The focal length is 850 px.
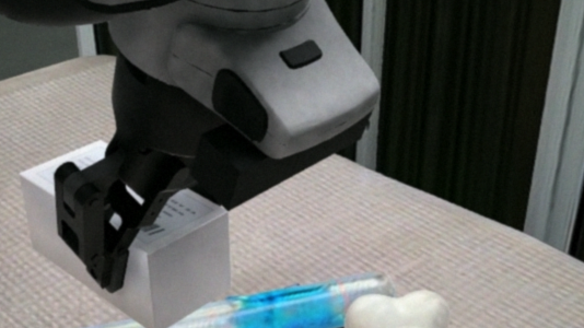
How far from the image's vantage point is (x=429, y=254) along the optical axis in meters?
0.83

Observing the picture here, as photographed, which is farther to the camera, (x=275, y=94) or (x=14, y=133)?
(x=14, y=133)

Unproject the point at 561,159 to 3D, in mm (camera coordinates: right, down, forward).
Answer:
(374, -7, 1177)

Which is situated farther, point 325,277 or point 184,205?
point 325,277

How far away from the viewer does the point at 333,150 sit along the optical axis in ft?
1.34

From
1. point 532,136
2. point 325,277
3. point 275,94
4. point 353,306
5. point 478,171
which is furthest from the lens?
point 478,171

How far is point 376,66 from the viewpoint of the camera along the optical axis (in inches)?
63.57

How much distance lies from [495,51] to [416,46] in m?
0.24

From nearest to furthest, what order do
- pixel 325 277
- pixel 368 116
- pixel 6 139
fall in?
pixel 368 116
pixel 325 277
pixel 6 139

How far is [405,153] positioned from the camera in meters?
1.60

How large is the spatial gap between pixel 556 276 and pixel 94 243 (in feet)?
1.67

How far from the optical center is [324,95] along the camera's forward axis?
1.178ft

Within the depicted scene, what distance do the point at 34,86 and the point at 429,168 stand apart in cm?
70.4

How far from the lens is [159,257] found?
470 millimetres

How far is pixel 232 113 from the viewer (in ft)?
1.18

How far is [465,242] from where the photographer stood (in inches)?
33.43

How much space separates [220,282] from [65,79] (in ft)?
2.43

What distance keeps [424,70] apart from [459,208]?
1.939ft

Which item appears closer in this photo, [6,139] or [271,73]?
[271,73]

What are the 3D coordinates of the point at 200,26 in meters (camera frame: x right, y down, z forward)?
(-0.037, -0.056, 0.349)

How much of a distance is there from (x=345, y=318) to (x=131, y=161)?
1.075 feet

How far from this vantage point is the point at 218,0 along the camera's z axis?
34.4 centimetres

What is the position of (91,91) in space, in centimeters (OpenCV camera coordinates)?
(-26.9, -9.7, 114.8)
